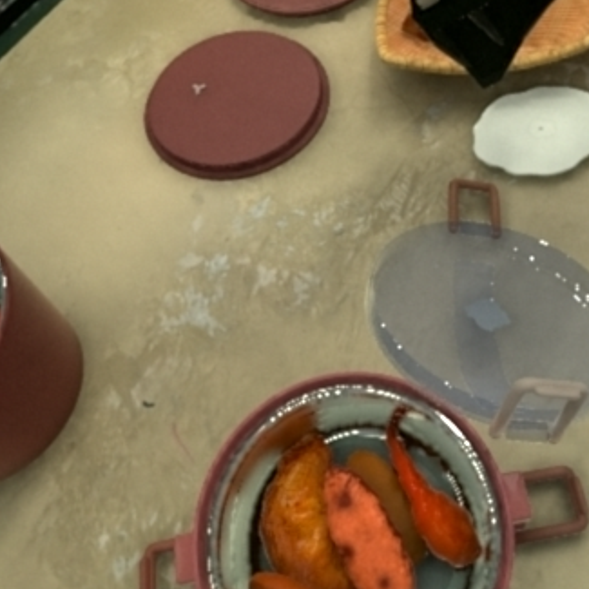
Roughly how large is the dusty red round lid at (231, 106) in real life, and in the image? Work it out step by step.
Physical span ≈ 14.0 cm
Endpoints: (145, 106), (329, 106)
Span in pixels = 329 - 145 = 184 px
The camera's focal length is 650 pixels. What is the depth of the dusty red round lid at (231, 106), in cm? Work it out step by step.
Depth = focal length × physical span / span in pixels = 650 × 14.0 / 184 = 49.5 cm
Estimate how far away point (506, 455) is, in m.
0.357
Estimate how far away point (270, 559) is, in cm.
32.2
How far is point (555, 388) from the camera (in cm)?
26.8
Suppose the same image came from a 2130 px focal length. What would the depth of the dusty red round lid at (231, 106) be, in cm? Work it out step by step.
Depth = focal length × physical span / span in pixels = 2130 × 14.0 / 184 = 162.1 cm
